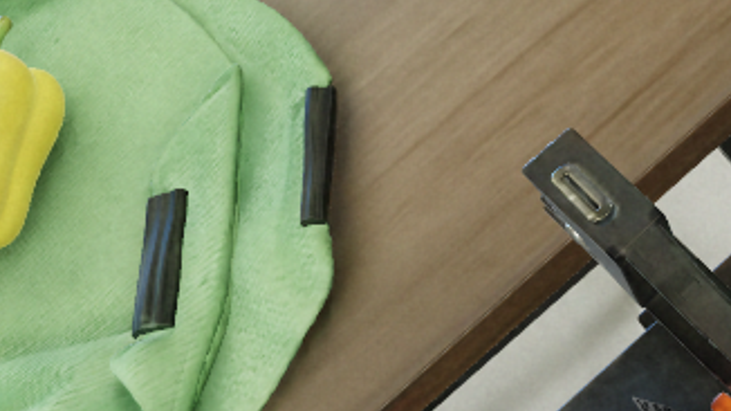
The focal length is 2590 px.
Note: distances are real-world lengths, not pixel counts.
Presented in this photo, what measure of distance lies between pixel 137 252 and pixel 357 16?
0.325 feet

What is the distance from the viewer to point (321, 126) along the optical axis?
771 mm

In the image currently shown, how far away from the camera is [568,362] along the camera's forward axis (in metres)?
1.522

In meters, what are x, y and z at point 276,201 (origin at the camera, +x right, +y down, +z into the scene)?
(-0.026, -0.001, 0.769)

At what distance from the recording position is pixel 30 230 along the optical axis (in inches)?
31.67

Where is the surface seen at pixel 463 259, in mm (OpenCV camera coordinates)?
(28, 15, 743)

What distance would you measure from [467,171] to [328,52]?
6.8 centimetres

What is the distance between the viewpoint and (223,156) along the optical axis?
0.779m

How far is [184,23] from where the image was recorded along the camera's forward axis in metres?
0.815

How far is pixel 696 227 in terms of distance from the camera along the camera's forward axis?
1.528 metres

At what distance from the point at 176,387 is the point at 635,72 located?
0.160 meters

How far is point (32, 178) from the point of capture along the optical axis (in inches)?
31.44

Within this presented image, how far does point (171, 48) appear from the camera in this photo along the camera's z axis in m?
0.813
